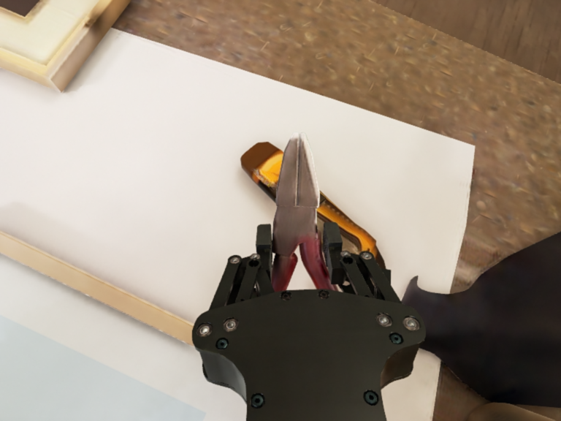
sideways move needed to align with pixel <188, 17>?
(A) left 10.3 centimetres (B) right 10.3 centimetres
Answer:
(A) left 10.3 centimetres
How far apart are the fingertips and pixel <345, 52>?
(A) 15.3 centimetres (B) 39.7 centimetres (C) 24.7 centimetres (D) 64.0 centimetres
Answer:
(C) 24.7 centimetres
How far into the scene is pixel <188, 17>, counting from the camera?
(A) 49.3 centimetres (B) 32.2 centimetres
Answer:
(B) 32.2 centimetres
From the tips of the fingers, how far forward along the approach axis is pixel <386, 50>?
(A) 24.1 centimetres (B) 11.5 centimetres (C) 50.5 centimetres
Answer:
(A) 24.1 centimetres
